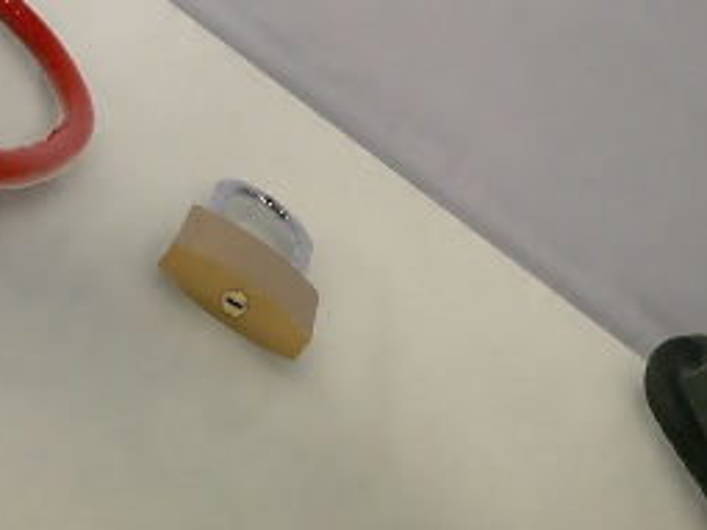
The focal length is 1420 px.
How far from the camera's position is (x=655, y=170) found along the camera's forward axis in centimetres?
80.7

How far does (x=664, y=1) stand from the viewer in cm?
77.5

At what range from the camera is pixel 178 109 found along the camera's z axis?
645mm

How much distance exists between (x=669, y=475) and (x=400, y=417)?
8.53 inches

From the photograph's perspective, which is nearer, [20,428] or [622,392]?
[20,428]

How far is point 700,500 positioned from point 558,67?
255 mm

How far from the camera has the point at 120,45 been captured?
26.21 inches

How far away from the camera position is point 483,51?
2.594 feet

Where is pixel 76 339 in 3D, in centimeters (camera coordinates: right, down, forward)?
(-7.9, 2.1, 41.1)

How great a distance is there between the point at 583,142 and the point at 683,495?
22.4 cm

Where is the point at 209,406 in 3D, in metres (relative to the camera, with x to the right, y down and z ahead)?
(-0.043, 0.043, 0.431)

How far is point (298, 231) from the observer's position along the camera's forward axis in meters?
0.579

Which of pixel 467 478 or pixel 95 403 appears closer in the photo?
pixel 95 403

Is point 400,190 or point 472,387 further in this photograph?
point 400,190

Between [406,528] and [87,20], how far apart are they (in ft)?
1.055

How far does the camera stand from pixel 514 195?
2.680 feet

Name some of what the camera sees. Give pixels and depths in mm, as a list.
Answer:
- large brass padlock (214, 265): 477 mm

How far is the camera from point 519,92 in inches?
31.38
